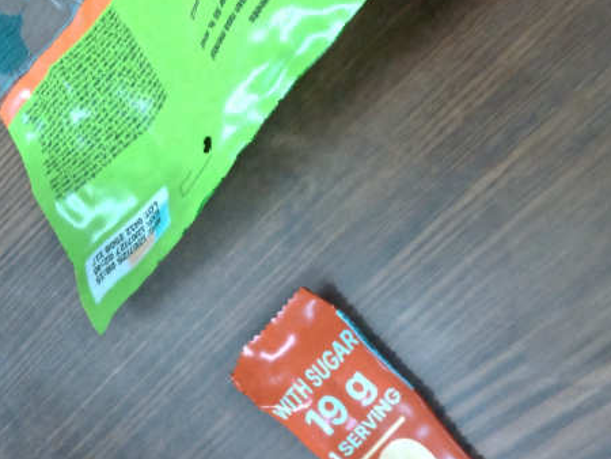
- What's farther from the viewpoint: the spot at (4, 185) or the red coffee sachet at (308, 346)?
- the spot at (4, 185)
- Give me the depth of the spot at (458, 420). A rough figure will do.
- 17 cm
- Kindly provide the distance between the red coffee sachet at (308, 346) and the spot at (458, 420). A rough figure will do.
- 4 cm
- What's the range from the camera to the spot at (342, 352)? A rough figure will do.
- 17 cm
